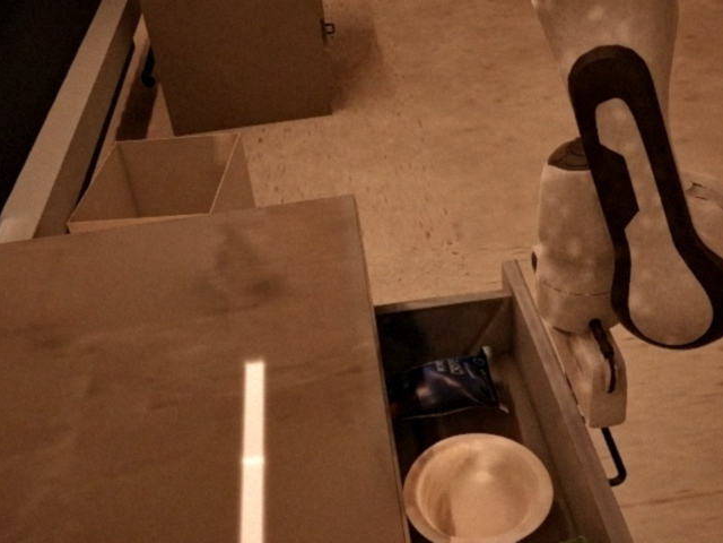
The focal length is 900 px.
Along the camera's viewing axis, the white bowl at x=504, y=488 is 95.3 cm out.
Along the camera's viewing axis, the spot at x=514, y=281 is 109.8 cm out.
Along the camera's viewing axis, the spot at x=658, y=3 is 65.2 cm out.
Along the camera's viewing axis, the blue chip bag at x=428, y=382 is 100.9 cm out.
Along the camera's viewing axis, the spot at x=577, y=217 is 77.7 cm out.
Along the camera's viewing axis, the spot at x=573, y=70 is 66.6 cm out.
